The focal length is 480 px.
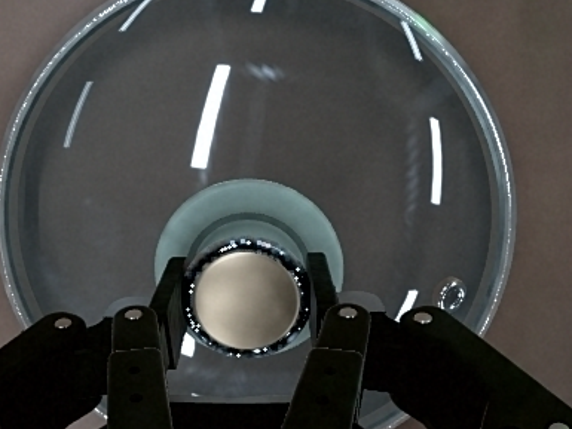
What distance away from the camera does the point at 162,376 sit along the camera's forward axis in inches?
3.62

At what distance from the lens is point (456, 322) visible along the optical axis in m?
0.112

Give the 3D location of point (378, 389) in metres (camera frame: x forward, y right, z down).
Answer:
(0.120, 0.024, 0.046)

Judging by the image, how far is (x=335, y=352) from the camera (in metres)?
0.099

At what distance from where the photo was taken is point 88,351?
0.113 metres

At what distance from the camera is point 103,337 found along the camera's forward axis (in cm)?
11.8

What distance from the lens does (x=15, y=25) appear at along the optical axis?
195mm

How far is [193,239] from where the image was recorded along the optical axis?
0.560 feet

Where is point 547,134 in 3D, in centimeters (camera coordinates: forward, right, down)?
(23.3, 14.2, -4.1)

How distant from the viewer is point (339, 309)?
12.3 cm

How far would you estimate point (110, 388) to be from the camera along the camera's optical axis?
0.086 meters

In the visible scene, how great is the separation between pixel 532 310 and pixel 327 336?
8.01 inches

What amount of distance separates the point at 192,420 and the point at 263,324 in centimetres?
6.5

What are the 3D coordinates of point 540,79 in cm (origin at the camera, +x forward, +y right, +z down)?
(22.5, 13.6, -6.9)
